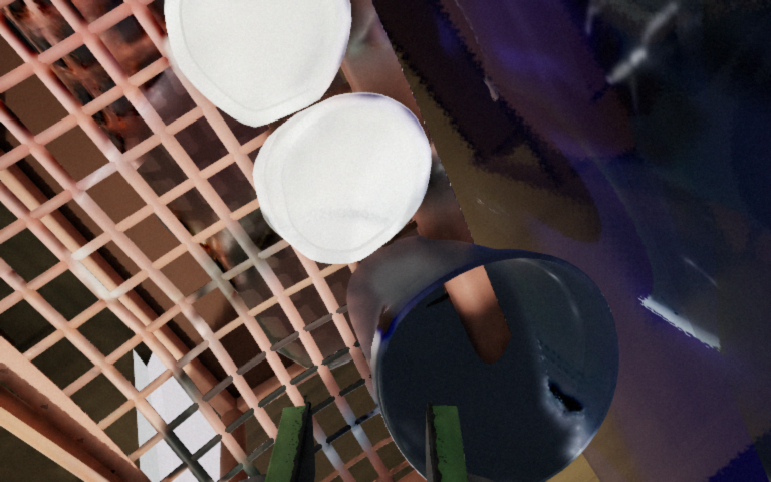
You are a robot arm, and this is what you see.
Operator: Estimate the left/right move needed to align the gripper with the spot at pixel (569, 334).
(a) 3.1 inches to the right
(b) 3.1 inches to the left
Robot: a
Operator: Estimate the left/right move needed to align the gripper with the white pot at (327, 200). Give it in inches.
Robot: 0.7 inches to the left
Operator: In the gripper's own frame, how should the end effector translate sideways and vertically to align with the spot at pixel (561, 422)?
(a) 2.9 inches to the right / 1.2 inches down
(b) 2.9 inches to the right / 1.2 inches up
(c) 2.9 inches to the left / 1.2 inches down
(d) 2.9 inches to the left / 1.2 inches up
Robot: a
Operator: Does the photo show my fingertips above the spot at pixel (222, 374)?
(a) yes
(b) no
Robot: b
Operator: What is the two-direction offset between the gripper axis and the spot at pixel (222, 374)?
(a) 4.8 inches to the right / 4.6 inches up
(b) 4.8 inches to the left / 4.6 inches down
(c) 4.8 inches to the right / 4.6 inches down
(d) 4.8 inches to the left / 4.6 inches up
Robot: b
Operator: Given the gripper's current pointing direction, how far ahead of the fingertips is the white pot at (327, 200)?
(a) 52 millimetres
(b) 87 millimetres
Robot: a
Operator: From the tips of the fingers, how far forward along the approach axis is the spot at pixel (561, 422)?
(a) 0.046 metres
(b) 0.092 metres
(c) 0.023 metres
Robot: a
